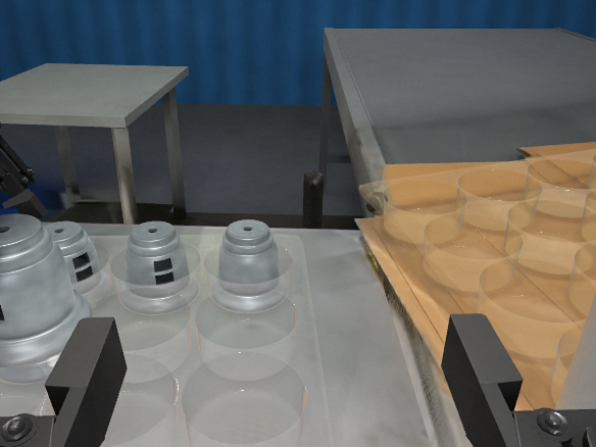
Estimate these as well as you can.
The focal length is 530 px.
Operator: How far ahead along the tool axis is the spot at (x=16, y=350) from the TCP?
Robot: 182 mm
Operator: Measure the sideways offset of the spot at (x=16, y=350) from the jaws.
Robot: Left by 177 mm
